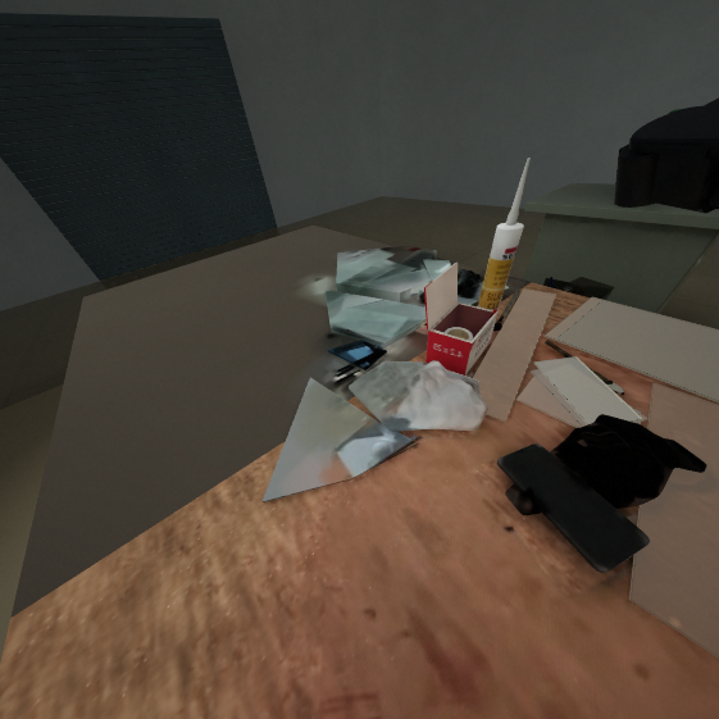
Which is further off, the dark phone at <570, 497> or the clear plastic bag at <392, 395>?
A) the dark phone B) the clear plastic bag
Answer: B) the clear plastic bag
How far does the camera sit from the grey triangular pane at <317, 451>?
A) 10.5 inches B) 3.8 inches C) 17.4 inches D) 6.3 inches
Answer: C) 17.4 inches
